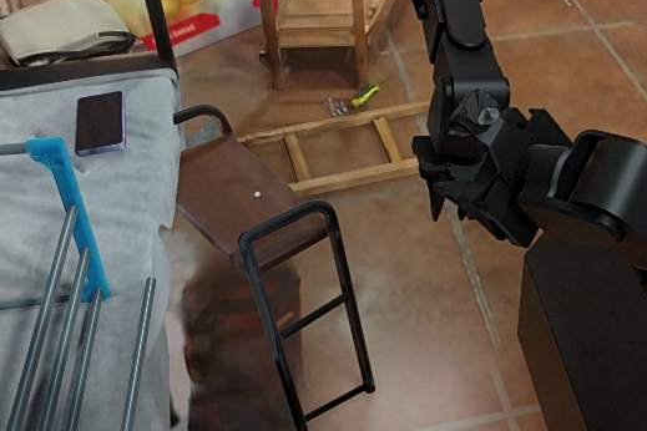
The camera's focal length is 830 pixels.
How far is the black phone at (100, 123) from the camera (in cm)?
138.9
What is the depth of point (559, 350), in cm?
124.3
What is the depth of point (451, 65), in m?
0.894
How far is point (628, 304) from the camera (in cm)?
130.8
